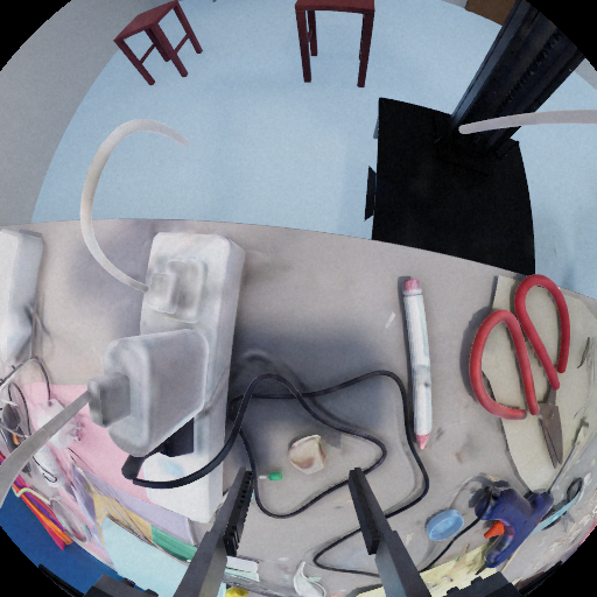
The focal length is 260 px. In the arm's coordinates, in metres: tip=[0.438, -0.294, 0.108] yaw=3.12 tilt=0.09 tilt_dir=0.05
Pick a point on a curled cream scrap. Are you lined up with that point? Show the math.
Curled cream scrap: at (302, 455)
Where the gripper would land: (303, 457)
Offset right in the image ≈ -0.001 m
Offset up in the image ≈ 0.001 m
Image right, in the arm's axes = (cos(yaw), sin(yaw)) = (cos(3.12), sin(3.12)) = (-1.000, 0.022)
Image up, in the arm's axes = (-sin(yaw), cos(yaw)) = (-0.022, -1.000)
Move = offset right × image right + offset up × image up = -0.001 × (-1.000, 0.022) + 0.001 × (-0.022, -1.000) = (0.001, -0.001) m
Target = tip + move = (0.438, -0.294) + (0.001, -0.001) = (0.439, -0.295) m
Length of the move = √(0.001² + (-0.001)²) = 0.001 m
Lined up (within 0.02 m)? 0.001 < 0.02, so yes
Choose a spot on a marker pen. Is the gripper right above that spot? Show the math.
Marker pen: at (422, 362)
Where the gripper would land: (303, 457)
Offset right in the image ≈ 0.071 m
Offset up in the image ≈ 0.062 m
Image right, in the arm's axes = (cos(yaw), sin(yaw)) = (cos(3.12), sin(3.12)) = (-1.000, 0.022)
Image up, in the arm's axes = (-sin(yaw), cos(yaw)) = (-0.022, -1.000)
Move = offset right × image right + offset up × image up = 0.071 × (-1.000, 0.022) + 0.062 × (-0.022, -1.000) = (-0.072, -0.060) m
Target = tip + move = (0.438, -0.294) + (-0.072, -0.060) = (0.366, -0.354) m
Length of the move = √((-0.072)² + (-0.060)²) = 0.094 m
Lined up (within 0.02 m)? 0.094 ≥ 0.02, so no
